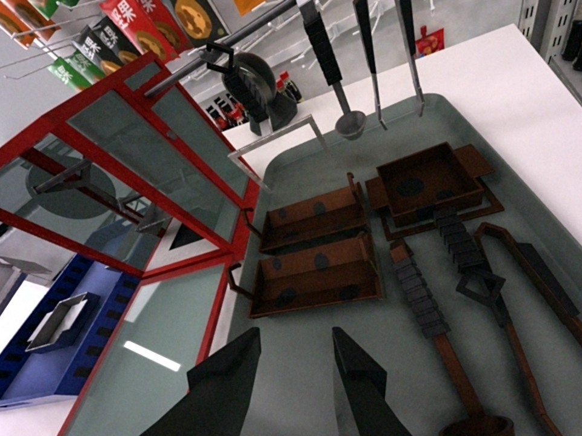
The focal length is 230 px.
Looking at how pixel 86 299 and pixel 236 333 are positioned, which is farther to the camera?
pixel 86 299

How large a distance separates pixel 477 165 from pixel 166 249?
0.379 meters

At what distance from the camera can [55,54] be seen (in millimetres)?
1223

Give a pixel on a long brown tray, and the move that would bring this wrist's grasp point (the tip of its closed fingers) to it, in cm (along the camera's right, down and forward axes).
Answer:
(319,274), offset (2.5, -0.1, 10.7)

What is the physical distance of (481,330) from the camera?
0.412 ft

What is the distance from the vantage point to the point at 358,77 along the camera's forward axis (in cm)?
83.8

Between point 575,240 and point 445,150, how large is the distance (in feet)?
0.407

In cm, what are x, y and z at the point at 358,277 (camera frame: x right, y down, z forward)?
(5.7, 4.7, 17.4)

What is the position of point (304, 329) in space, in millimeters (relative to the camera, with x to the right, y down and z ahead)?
(15, 93, 189)

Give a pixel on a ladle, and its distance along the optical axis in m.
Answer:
(415, 289), 0.141 m

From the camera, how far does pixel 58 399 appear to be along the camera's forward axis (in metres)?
0.288

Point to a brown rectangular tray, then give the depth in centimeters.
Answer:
(433, 189), 19.6 centimeters

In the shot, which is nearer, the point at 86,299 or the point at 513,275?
the point at 513,275

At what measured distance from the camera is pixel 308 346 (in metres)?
0.179

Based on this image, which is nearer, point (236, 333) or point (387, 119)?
point (236, 333)

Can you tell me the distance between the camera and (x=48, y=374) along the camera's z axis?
1.120ft

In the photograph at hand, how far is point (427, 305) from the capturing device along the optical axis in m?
0.133

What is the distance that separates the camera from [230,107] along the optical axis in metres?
0.915

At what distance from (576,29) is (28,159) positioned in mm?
1140

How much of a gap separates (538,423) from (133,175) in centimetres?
29.5
